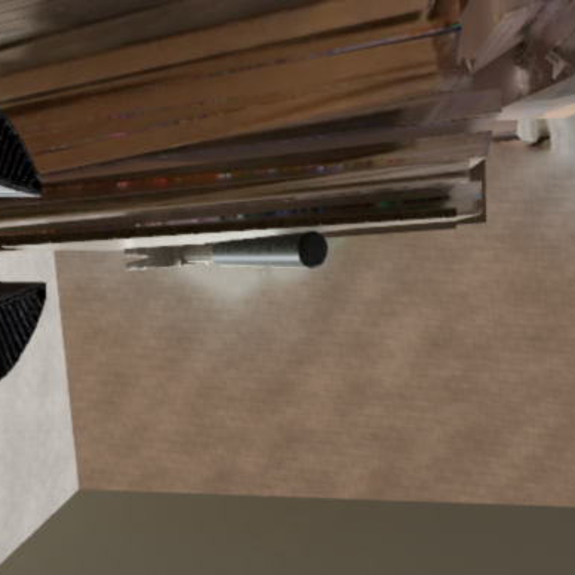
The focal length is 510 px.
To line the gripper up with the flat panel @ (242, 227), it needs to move 8.2 cm right.
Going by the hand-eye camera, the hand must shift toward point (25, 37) up.
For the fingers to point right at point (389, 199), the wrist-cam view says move up.
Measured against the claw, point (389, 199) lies right.
